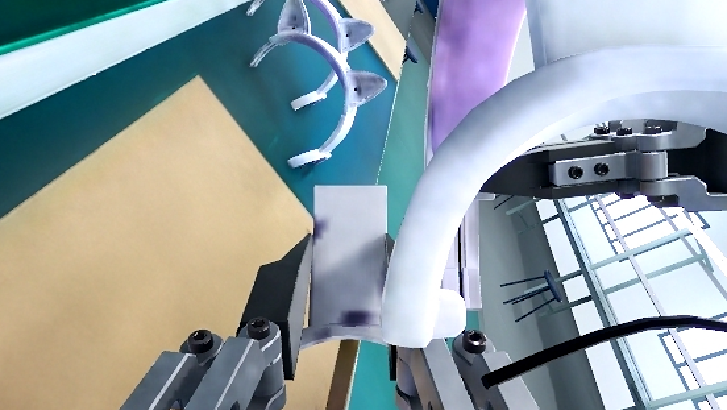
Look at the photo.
Say the depth of the spot at pixel (65, 334). Reply in plain English.
11.3 inches or so.

Tell me the distance from the viewpoint to the spot at pixel (29, 400). Reply in plain English.
10.1 inches, roughly.

How do the spot at pixel (244, 124) and the spot at pixel (323, 371) compare, which is closer to the camera? Reply in plain English.
Should be the spot at pixel (323, 371).

The spot at pixel (244, 124) and the spot at pixel (601, 42): distance? Reply in plain English.
About 20.9 inches, straight-line.

I need to know which is nearer the camera, the spot at pixel (601, 42) or the spot at pixel (55, 110). Reply in plain English.
The nearer one is the spot at pixel (601, 42).

